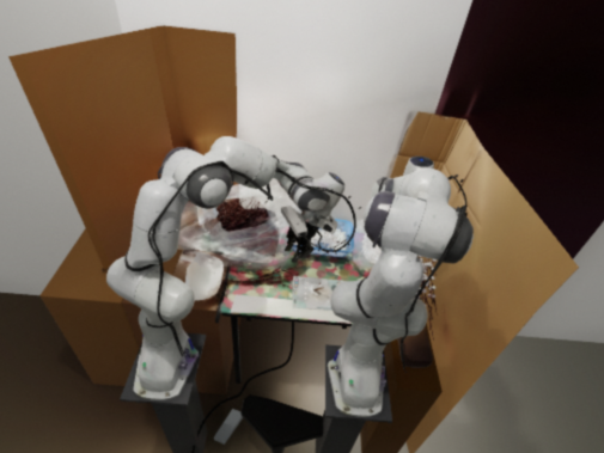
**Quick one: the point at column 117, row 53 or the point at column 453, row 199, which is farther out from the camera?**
The point at column 453, row 199.

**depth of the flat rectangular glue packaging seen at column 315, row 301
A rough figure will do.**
146 cm.

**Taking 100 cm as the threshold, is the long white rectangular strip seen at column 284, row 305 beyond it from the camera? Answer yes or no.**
Yes.

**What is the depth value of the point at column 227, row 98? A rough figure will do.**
137 cm.

